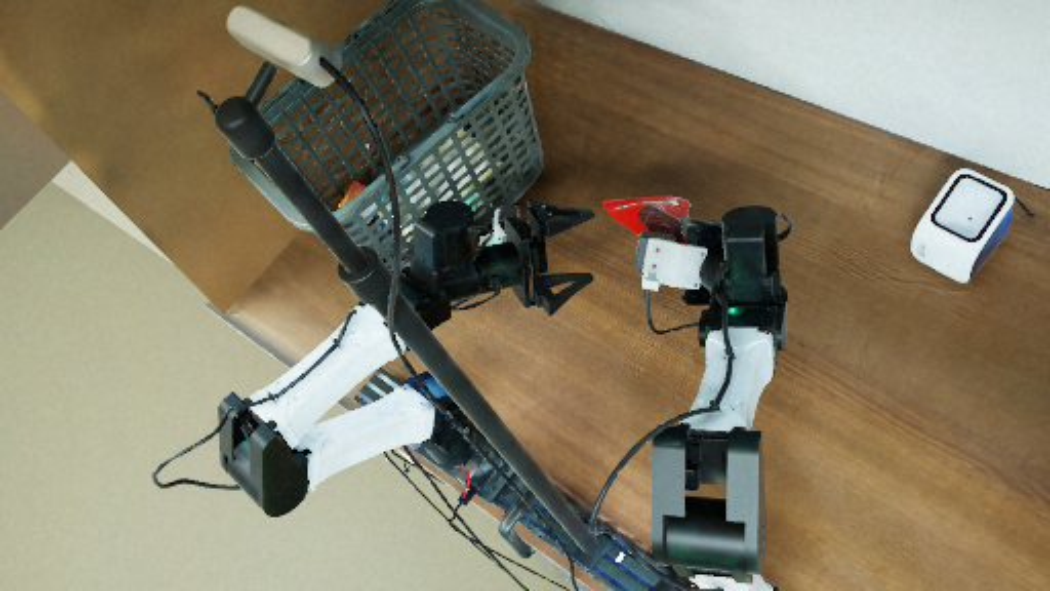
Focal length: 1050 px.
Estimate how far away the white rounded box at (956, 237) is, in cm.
135.4
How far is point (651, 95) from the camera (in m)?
1.76
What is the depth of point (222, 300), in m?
1.76
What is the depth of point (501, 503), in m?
1.42
